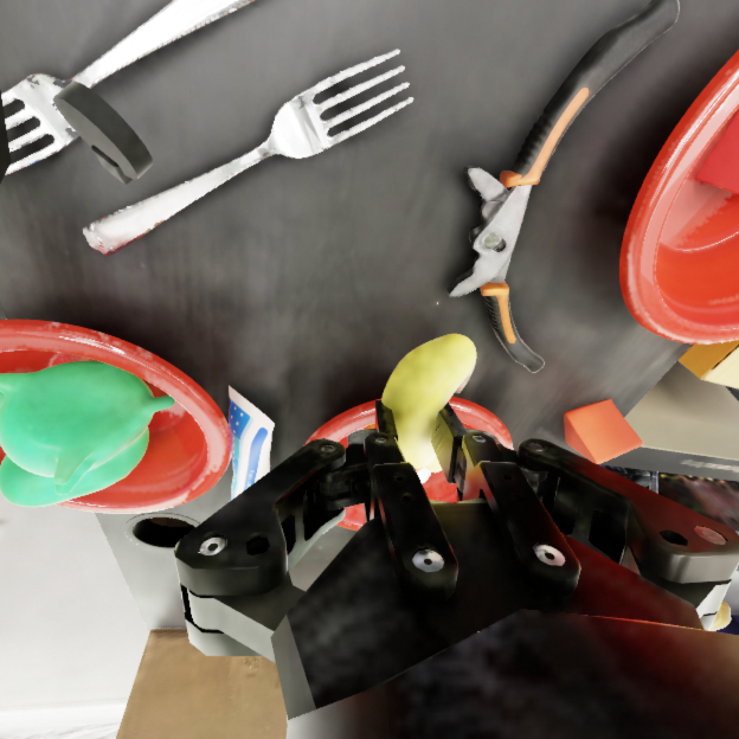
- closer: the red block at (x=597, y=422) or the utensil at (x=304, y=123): The utensil
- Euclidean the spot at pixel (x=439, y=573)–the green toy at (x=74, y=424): 20.8 cm
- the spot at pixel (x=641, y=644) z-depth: 3.9 cm
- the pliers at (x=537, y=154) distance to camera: 18.3 cm
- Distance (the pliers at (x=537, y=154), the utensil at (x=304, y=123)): 11.8 cm
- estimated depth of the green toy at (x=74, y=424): 19.1 cm
